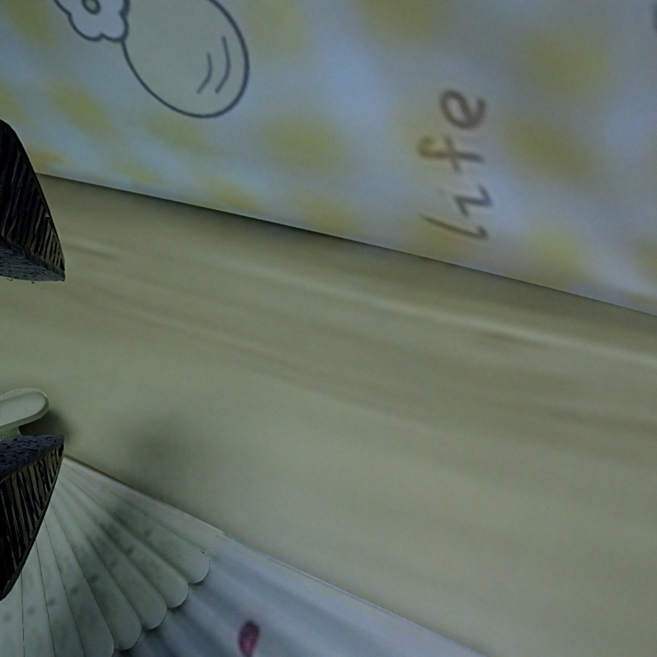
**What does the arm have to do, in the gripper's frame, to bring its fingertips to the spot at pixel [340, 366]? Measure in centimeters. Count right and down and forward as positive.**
7.4, 0.4, 7.2

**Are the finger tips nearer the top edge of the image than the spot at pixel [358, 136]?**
No.

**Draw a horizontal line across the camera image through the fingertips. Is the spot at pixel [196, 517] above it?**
No.

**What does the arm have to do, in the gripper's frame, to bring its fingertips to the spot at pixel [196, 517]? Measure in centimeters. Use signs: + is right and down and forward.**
3.1, 5.1, 3.6

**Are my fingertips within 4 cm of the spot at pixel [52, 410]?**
No.

